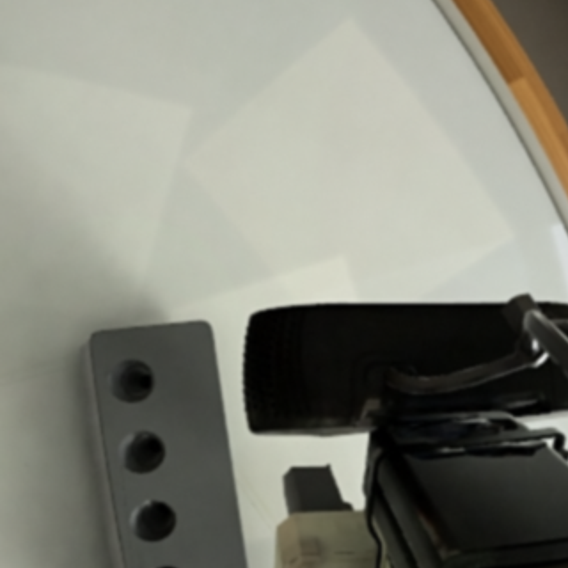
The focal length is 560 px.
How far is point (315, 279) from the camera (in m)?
0.277
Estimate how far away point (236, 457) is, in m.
0.248
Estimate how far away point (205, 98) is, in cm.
26.9
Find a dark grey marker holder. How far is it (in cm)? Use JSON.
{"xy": [160, 418], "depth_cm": 20.4}
